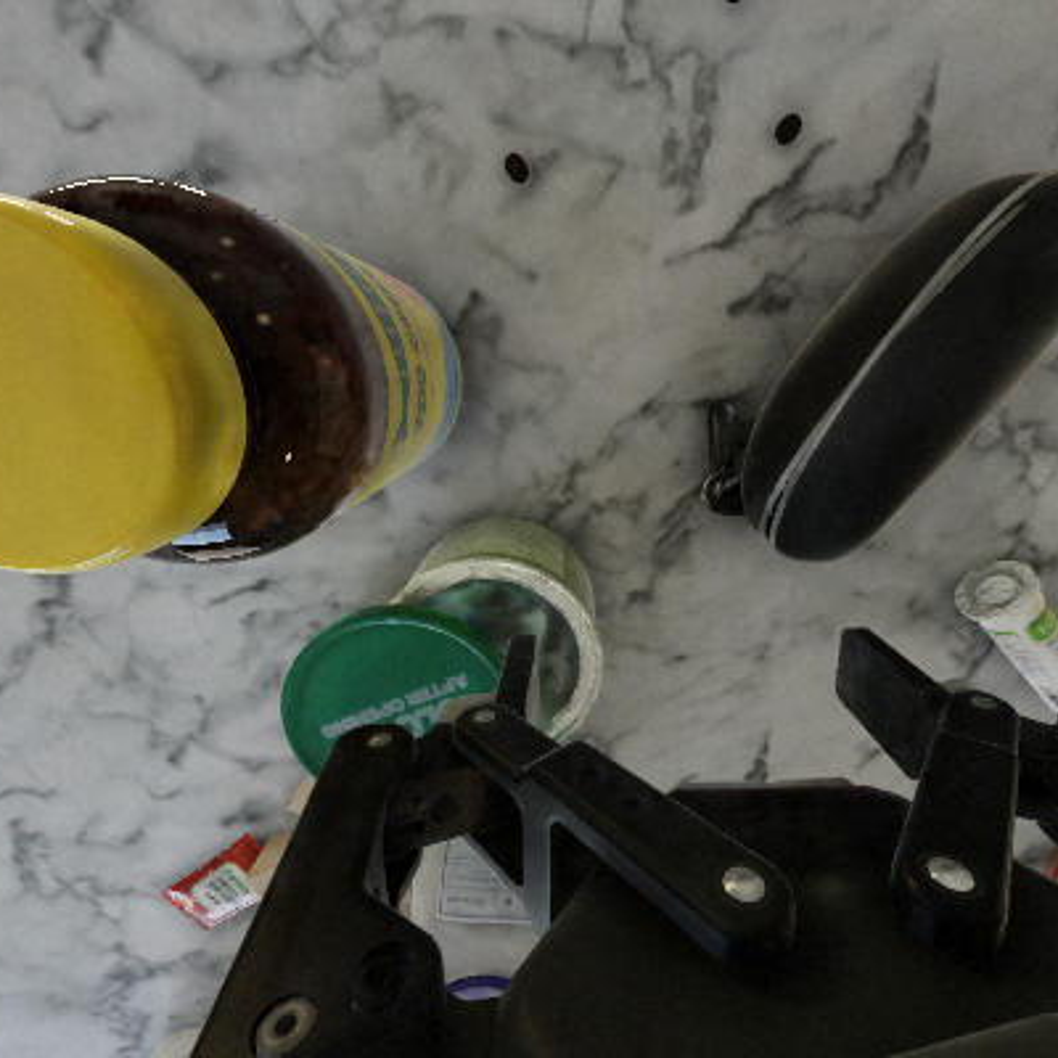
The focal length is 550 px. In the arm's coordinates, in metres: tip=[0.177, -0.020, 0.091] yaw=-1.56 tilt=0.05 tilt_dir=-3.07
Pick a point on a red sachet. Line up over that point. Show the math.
Red sachet: pixel (212, 887)
Where the gripper would land: (640, 543)
Error right in the picture ≈ -0.227 m
Error up in the picture ≈ -0.189 m
Picture right, in the arm's axes = (cos(yaw), sin(yaw)) = (cos(-1.56), sin(-1.56)) = (0.011, -1.000)
Picture up, in the arm's axes = (-sin(yaw), cos(yaw)) = (1.000, 0.011)
Move = error right * picture right + error up * picture up = -0.227 * (0.011, -1.000) + (-0.189) * (1.000, 0.011) = (-0.191, 0.225) m
New position = tip + move = (0.177, -0.020) + (-0.191, 0.225) = (-0.014, 0.205) m
Distance to move = sqrt((-0.191)^2 + 0.225^2) = 0.295 m
Lined up to begin with (within 0.02 m)? 0.295 >= 0.02, so no
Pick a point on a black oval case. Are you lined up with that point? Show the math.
Black oval case: pixel (948, 321)
Where the gripper would land: (640, 543)
Error right in the picture ≈ 0.083 m
Error up in the picture ≈ 0.094 m
Picture right, in the arm's axes = (cos(yaw), sin(yaw)) = (cos(-1.56), sin(-1.56)) = (0.011, -1.000)
Picture up, in the arm's axes = (-sin(yaw), cos(yaw)) = (1.000, 0.011)
Move = error right * picture right + error up * picture up = 0.083 * (0.011, -1.000) + 0.094 * (1.000, 0.011) = (0.095, -0.082) m
New position = tip + move = (0.177, -0.020) + (0.095, -0.082) = (0.272, -0.102) m
Distance to move = sqrt(0.095^2 + (-0.082)^2) = 0.125 m
Lined up (within 0.02 m)? 0.125 >= 0.02, so no
